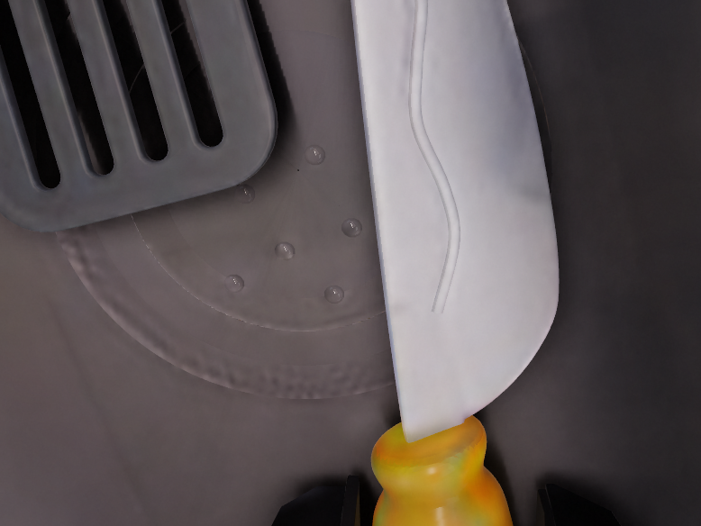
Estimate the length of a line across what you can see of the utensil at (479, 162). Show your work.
Real size ≈ 2.0 cm
Opposite edges: (368, 168), (544, 159)
Size in pixels = √((544 − 368)² + (168 − 159)²) = 176 px
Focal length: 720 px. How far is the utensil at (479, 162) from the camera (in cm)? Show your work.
Depth = focal length × real size ÷ size in pixels = 720 × 2.0 ÷ 176 = 8.2 cm
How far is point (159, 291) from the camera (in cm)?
9.1
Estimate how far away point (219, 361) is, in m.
0.093
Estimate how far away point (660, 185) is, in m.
0.087
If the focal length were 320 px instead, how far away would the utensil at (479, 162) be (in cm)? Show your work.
Depth = focal length × real size ÷ size in pixels = 320 × 2.0 ÷ 176 = 3.6 cm
